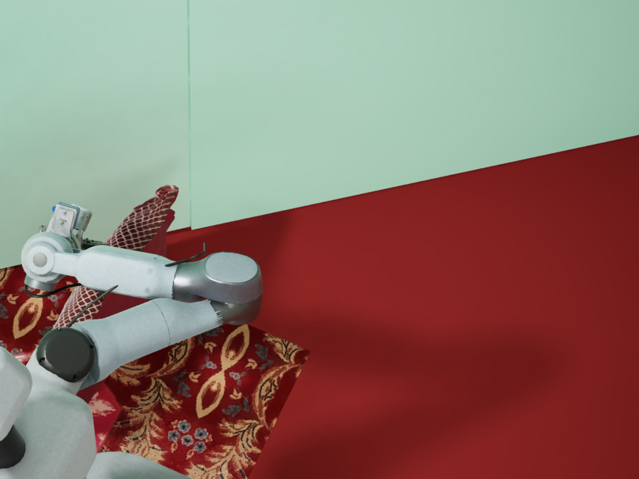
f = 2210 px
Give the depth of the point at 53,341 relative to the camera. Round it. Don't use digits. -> Three hundred eighty-two centimetres.
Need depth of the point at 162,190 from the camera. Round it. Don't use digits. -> Four hundred forty-three centimetres.
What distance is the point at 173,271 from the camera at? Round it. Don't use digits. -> Three hundred ninety-nine centimetres.
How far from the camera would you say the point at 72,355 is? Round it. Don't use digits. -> Three hundred eighty-two centimetres.
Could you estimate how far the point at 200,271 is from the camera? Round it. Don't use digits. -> Three hundred ninety-six centimetres.
